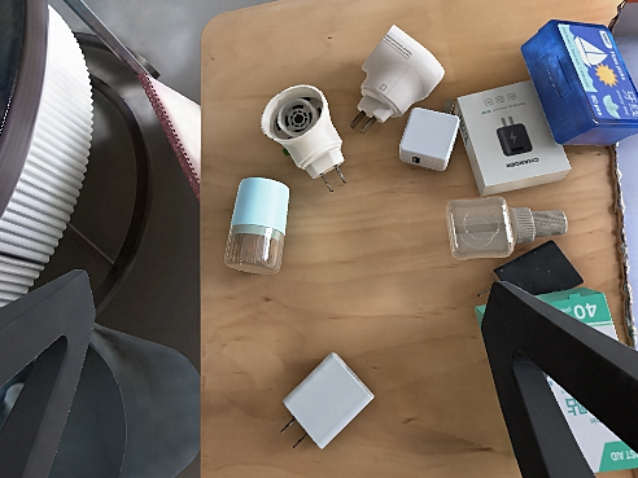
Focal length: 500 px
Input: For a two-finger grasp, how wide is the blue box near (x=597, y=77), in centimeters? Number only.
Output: 6.1
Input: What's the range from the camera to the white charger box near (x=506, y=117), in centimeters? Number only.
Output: 36.5
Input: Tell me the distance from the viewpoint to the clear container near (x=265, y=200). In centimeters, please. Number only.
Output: 37.9
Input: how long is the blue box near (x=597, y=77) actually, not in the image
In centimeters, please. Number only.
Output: 9.6
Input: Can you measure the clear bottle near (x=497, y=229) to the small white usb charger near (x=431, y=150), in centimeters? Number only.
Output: 7.2
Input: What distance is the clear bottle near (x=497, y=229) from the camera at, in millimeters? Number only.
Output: 340
